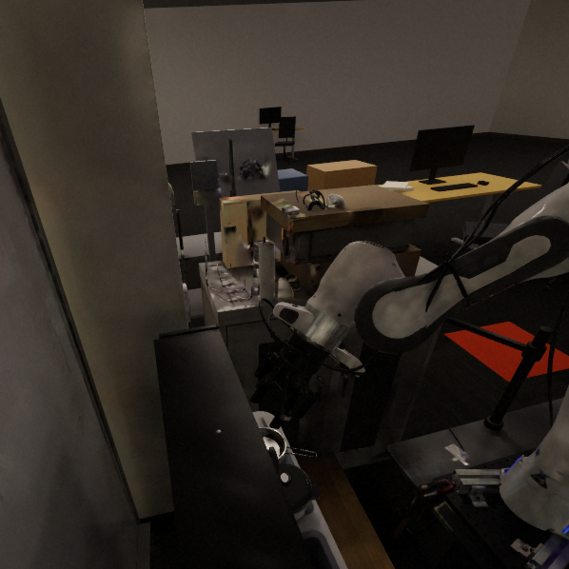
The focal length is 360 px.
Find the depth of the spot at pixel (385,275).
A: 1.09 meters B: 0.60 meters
B
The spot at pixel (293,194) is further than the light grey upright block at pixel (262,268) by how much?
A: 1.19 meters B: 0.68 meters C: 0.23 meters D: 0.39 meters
C
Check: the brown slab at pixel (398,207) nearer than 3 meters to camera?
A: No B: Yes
B
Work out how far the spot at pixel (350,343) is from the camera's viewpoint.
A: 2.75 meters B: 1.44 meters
B
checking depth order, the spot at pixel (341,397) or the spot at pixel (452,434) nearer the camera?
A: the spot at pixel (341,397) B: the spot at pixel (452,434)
B
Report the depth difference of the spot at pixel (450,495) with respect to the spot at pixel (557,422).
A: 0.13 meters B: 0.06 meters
A
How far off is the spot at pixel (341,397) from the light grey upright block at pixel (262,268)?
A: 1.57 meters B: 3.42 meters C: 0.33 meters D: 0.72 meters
D
